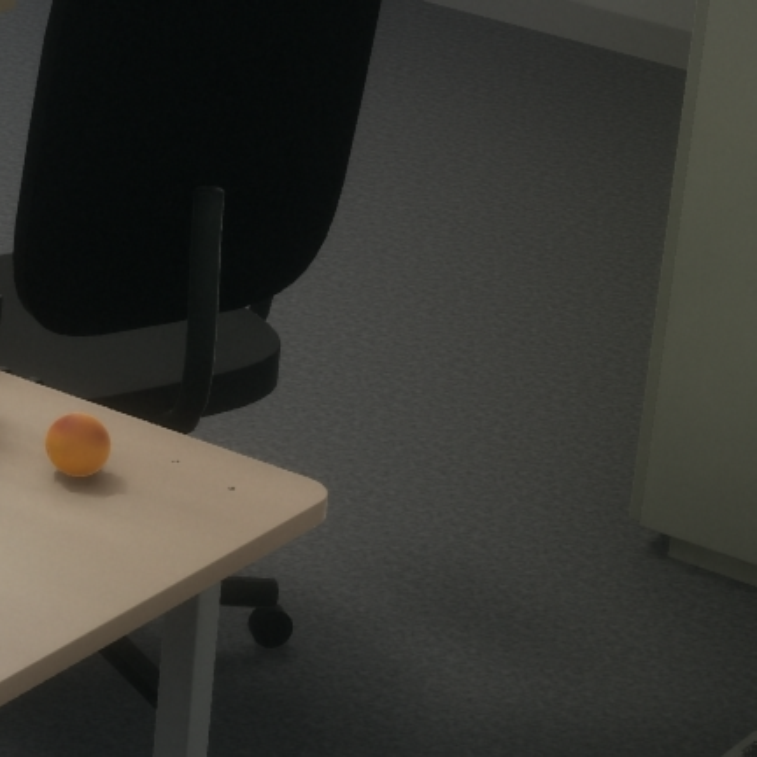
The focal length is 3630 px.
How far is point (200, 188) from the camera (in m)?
4.273
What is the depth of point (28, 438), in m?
3.598
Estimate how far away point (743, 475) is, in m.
5.046
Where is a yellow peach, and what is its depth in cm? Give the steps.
Pixel: (90, 442)
Opposite edges: (45, 445), (110, 445)
Span in the image = 110 - 45 = 65 px
Actual span ≈ 6.3 cm
Distance from the camera = focal length × actual span / span in the image = 3630 × 6.3 / 65 = 351.8 cm
